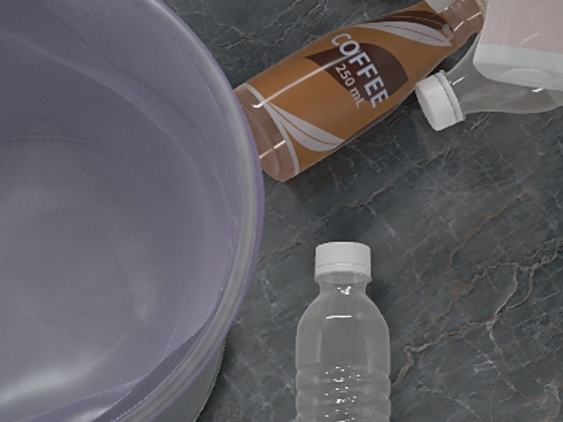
What's the distance between pixel <446, 260> and pixel <313, 210>?
1) 0.38 m 2) 0.18 m 3) 0.08 m
3

For this image, determine the depth of pixel <446, 260>.
1) 0.50 m 2) 0.77 m 3) 1.77 m 4) 1.17 m
3

Tell me how far into the scene pixel <351, 124> sits, measured from the camera.
1) 5.95 m 2) 3.95 m 3) 2.62 m 4) 1.74 m
4

How far is pixel <401, 336> from where the picture was taken?
1) 1.76 m 2) 3.82 m
1

What's the straight distance from pixel <305, 121> over to pixel <351, 124>? (Unit: metres)
0.03 m

Depth estimate for pixel <466, 160>, please.
1) 0.37 m 2) 1.79 m 3) 1.06 m 4) 0.63 m
2

From where this photo was taken, how far away is pixel <313, 210>?
1) 0.91 m 2) 1.78 m
2

